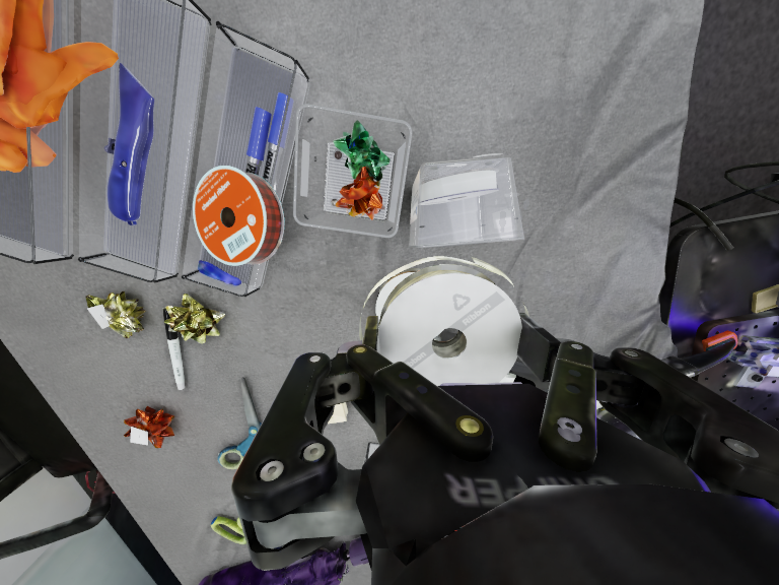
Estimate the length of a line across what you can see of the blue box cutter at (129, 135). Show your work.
Physical size ≈ 12.8 cm
Endpoints: (116, 217), (138, 80)
Size in the image = √((138 - 116)² + (217 - 80)²) = 139 px
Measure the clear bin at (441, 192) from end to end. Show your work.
Physical size ≈ 10.2 cm
Endpoints: (410, 206), (519, 195)
Size in the image = √((519 - 410)² + (206 - 195)²) = 110 px
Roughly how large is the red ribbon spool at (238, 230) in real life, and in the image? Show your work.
Physical size ≈ 9.5 cm
Endpoints: (238, 168), (238, 265)
Size in the image = 265 - 168 = 97 px
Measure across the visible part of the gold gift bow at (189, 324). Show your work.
Physical size ≈ 4.9 cm
Endpoints: (183, 338), (200, 304)
Size in the image = √((200 - 183)² + (338 - 304)²) = 38 px
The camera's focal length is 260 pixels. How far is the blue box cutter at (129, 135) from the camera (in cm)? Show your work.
Depth = focal length · physical size / size in the image = 260 · 12.8 / 139 = 23.9 cm
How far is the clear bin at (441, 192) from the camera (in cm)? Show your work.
Depth = focal length · physical size / size in the image = 260 · 10.2 / 110 = 24.1 cm
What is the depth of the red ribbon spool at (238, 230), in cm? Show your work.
Depth = focal length · physical size / size in the image = 260 · 9.5 / 97 = 25.5 cm
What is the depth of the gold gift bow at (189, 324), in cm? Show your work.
Depth = focal length · physical size / size in the image = 260 · 4.9 / 38 = 33.5 cm
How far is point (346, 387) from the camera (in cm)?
10.9
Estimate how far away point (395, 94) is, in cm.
28.2
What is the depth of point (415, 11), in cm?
26.0
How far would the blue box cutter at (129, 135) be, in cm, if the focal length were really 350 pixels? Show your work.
Depth = focal length · physical size / size in the image = 350 · 12.8 / 139 = 32.2 cm
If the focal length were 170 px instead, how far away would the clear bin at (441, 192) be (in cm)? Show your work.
Depth = focal length · physical size / size in the image = 170 · 10.2 / 110 = 15.8 cm
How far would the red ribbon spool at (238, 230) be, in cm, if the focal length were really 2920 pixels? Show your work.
Depth = focal length · physical size / size in the image = 2920 · 9.5 / 97 = 286.0 cm
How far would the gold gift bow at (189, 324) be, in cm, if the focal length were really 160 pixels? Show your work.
Depth = focal length · physical size / size in the image = 160 · 4.9 / 38 = 20.6 cm
